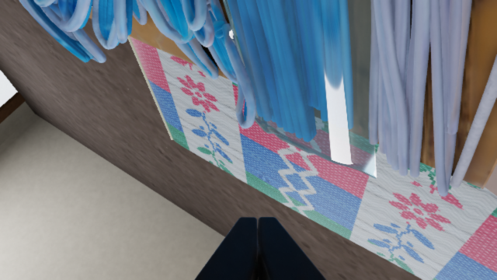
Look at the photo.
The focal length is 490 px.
The Euclidean distance from the gripper fingertips to the long white stick located at x=448, y=149 is 20.8 cm.
The axial distance from the jaws to the spot at pixel x=431, y=118 is 16.0 cm.
The arm's lateral step to align the jaws with the spot at pixel x=448, y=73 is 9.7 cm to the right.
Compared with the fingertips, the spot at pixel x=431, y=118 sits off to the side by 10.4 cm to the right.
To be level with the spot at pixel x=251, y=114, the gripper must still advance 20.4 cm.
